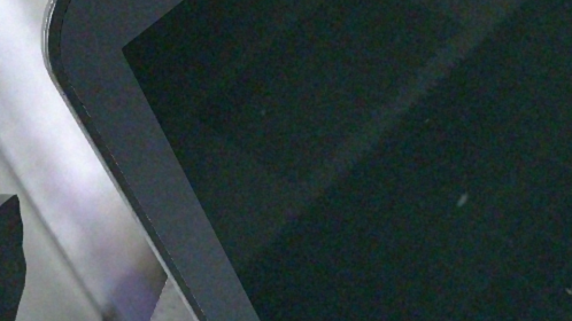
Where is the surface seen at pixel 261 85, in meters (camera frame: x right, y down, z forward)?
(-0.003, -0.010, 0.143)

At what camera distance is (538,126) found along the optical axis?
202mm

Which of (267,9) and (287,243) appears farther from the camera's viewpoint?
(287,243)

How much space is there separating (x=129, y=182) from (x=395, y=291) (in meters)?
0.07

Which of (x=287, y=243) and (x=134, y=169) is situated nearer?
(x=134, y=169)

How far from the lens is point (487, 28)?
0.17 metres

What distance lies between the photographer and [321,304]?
17.7 cm

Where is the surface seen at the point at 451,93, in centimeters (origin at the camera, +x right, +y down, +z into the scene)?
(2.8, -1.1, 17.6)

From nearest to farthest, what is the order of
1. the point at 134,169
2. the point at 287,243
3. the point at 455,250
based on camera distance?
the point at 134,169 < the point at 287,243 < the point at 455,250

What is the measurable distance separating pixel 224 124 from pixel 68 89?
26mm

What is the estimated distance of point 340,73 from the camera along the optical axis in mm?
154

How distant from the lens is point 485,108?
0.609 ft

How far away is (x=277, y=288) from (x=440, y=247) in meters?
0.04

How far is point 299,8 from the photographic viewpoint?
0.14 metres

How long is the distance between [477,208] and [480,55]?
0.116 ft

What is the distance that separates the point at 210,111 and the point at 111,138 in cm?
1.5

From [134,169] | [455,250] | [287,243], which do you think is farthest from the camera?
[455,250]

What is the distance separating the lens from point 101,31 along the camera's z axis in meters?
0.12

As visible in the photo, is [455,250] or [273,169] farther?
[455,250]

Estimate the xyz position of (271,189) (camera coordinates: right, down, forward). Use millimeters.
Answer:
(-2, 4, 155)

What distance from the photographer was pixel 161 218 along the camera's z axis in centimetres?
14.1

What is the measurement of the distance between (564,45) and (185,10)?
0.09 metres

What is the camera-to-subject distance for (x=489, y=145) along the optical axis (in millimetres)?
193
